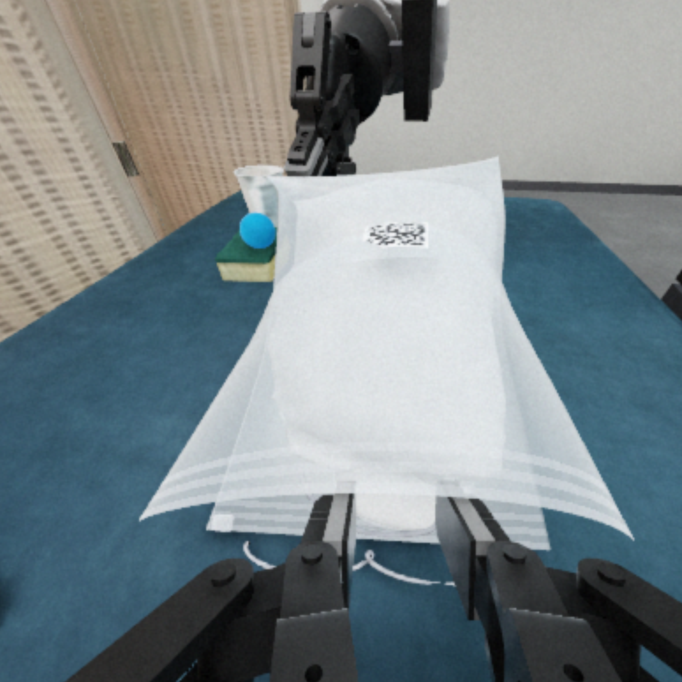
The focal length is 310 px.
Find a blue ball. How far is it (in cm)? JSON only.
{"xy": [263, 231], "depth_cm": 39.6}
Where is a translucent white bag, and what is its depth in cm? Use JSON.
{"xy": [341, 312], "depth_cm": 15.3}
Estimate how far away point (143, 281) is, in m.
0.412
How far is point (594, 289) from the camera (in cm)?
39.4
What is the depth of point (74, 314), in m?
0.355
